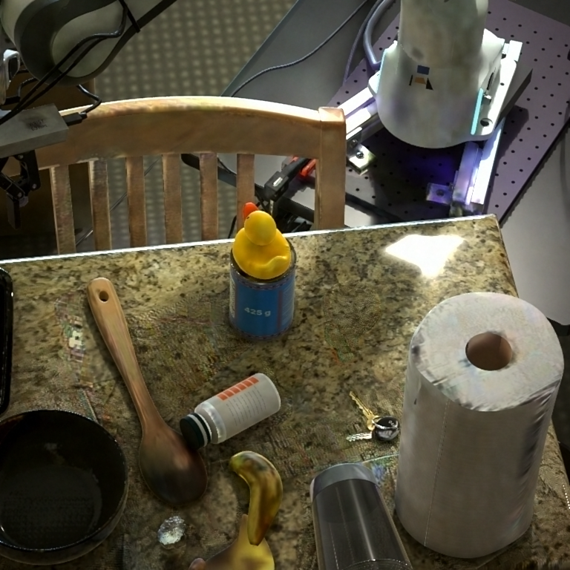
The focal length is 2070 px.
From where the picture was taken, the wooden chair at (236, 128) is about 2.52m away.
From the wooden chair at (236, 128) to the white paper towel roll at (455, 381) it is 0.62m.
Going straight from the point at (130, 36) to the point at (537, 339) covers 0.51m.
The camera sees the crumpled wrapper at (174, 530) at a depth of 2.19m.
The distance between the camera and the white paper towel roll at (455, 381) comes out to 2.02m.
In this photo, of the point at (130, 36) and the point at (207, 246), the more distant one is the point at (207, 246).
